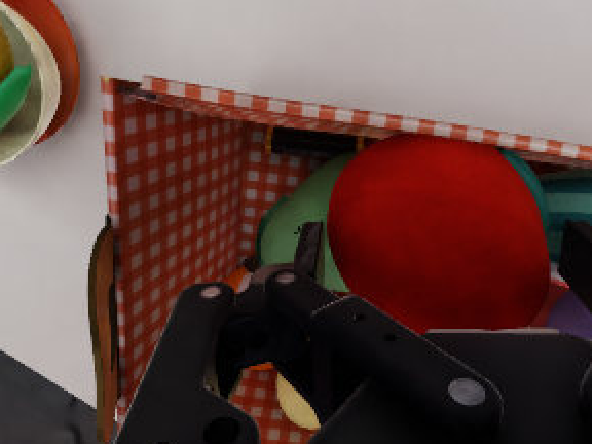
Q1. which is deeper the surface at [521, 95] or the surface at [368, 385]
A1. surface at [521, 95]

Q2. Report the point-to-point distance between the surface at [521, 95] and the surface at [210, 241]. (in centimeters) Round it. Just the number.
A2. 18

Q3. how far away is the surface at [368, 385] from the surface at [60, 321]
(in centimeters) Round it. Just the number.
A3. 28

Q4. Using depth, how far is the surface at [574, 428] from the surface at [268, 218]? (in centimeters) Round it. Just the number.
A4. 17

